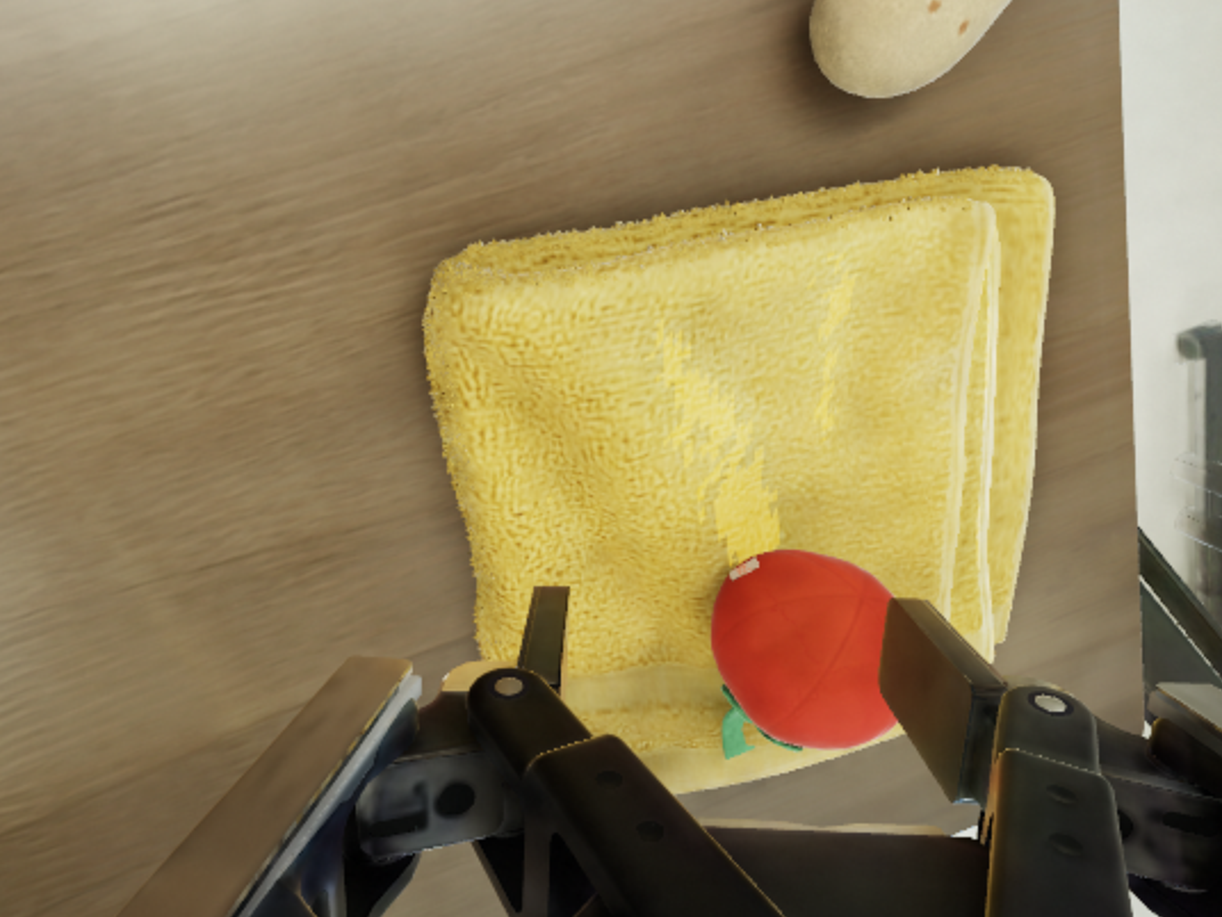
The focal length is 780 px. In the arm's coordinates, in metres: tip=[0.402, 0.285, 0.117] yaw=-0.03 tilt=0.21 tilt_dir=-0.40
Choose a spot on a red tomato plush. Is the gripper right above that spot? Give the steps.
Red tomato plush: pixel (792, 619)
Where the gripper would land: (662, 532)
Gap right in the image ≈ 0.025 m
Gap up in the image ≈ -0.011 m
Image right, in the arm's axes = (cos(yaw), sin(yaw)) = (cos(-0.03), sin(-0.03)) = (1.000, -0.030)
Image up, in the arm's axes = (-sin(yaw), cos(yaw)) = (0.030, 1.000)
Move = gap right × image right + gap up × image up = 0.025 × (1.000, -0.030) + (-0.011) × (0.030, 1.000) = (0.025, -0.012) m
Goal = tip + move = (0.402, 0.285) + (0.025, -0.012) = (0.427, 0.273) m
Length of the move = √(0.025² + (-0.012)²) = 0.028 m
Lined up (within 0.02 m)? 0.028 ≥ 0.02, so no
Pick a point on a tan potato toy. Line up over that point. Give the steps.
Tan potato toy: pixel (897, 44)
Where the gripper would land: (662, 532)
Gap right in the image ≈ 0.047 m
Gap up in the image ≈ 0.120 m
Image right, in the arm's axes = (cos(yaw), sin(yaw)) = (cos(-0.03), sin(-0.03)) = (1.000, -0.030)
Image up, in the arm's axes = (-sin(yaw), cos(yaw)) = (0.030, 1.000)
Move = gap right × image right + gap up × image up = 0.047 × (1.000, -0.030) + 0.120 × (0.030, 1.000) = (0.051, 0.119) m
Goal = tip + move = (0.402, 0.285) + (0.051, 0.119) = (0.453, 0.404) m
Length of the move = √(0.051² + 0.119²) = 0.129 m
Already lined up (within 0.02 m)? 0.129 ≥ 0.02, so no
